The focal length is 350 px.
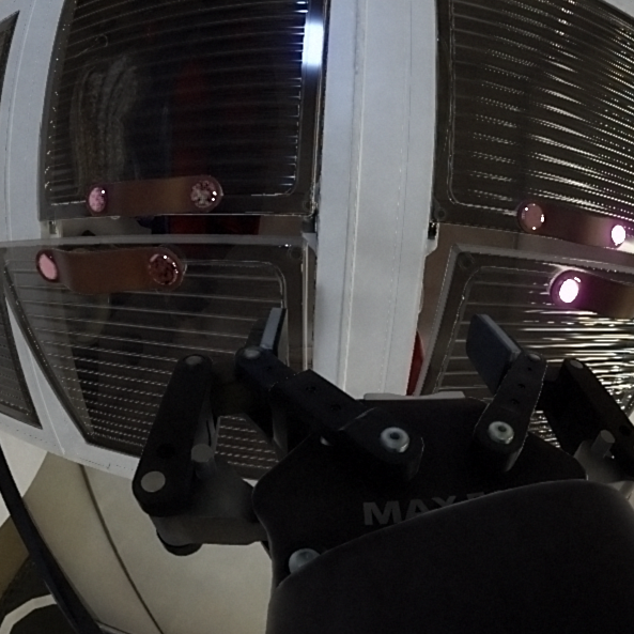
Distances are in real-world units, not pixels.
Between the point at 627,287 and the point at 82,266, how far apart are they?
0.847 ft

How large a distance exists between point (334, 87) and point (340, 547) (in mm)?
192

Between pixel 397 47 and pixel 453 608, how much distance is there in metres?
0.22

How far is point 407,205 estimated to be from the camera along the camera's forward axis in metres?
0.17

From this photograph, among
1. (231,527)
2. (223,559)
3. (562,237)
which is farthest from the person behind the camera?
(223,559)

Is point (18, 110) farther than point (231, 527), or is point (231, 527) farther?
point (18, 110)

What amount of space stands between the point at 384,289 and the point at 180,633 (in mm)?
1813

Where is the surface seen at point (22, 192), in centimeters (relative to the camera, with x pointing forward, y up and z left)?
(18.1, 8.9, 22.2)

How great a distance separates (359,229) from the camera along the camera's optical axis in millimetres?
181

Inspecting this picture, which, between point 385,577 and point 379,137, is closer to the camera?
point 385,577

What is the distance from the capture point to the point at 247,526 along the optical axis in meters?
0.06

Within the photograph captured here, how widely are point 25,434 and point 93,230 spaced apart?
0.773 feet

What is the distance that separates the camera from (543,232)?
0.17 meters

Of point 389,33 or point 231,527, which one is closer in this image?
point 231,527

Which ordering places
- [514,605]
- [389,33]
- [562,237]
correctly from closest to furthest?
[514,605], [389,33], [562,237]

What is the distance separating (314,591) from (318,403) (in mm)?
49

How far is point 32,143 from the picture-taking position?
0.17 metres

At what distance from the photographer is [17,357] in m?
0.23

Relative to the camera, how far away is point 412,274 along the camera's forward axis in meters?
0.19

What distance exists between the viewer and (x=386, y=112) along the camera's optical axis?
15.9cm

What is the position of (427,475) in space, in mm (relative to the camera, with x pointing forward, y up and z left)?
(69, -35, -24)

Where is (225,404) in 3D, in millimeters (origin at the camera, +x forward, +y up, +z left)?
(107, -29, 30)

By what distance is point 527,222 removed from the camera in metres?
0.17
